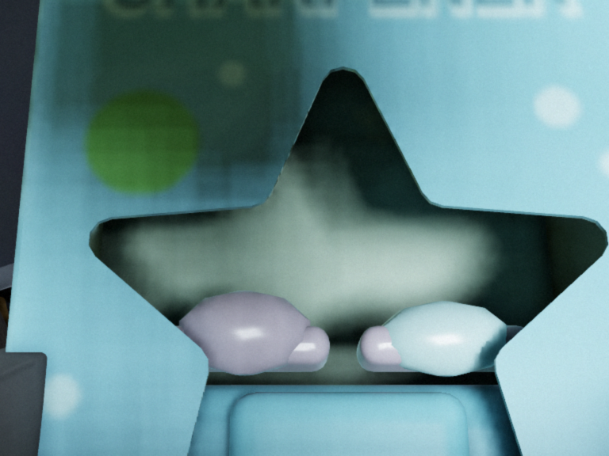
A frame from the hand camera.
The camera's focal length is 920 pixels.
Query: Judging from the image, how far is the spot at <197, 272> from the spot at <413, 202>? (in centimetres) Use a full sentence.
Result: The direct distance between the spot at <197, 272> and the spot at <413, 202> works out to 2.6 centimetres.
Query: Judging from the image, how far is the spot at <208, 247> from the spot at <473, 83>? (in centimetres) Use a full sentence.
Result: The direct distance between the spot at <208, 247> and the spot at <473, 83> works out to 3.9 centimetres.
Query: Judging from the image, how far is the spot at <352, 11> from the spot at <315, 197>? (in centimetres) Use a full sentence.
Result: The direct distance between the spot at <352, 11> and the spot at <315, 197> works out to 3.1 centimetres.
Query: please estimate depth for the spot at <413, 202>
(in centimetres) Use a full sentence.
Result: The camera depth at the spot at <413, 202> is 10.4 centimetres.
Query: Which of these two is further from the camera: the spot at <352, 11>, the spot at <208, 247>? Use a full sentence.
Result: For the spot at <352, 11> versus the spot at <208, 247>, the deeper object is the spot at <208, 247>.
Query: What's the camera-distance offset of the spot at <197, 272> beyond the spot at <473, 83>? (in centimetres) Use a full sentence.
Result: Taking the spot at <473, 83> as the reference, the spot at <197, 272> is farther away by 2.6 centimetres.
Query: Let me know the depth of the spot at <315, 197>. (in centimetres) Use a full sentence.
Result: The spot at <315, 197> has a depth from the camera of 10.4 centimetres.
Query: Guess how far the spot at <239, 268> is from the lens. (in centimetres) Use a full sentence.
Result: Relative to the camera, the spot at <239, 268> sits at a depth of 10.1 centimetres.
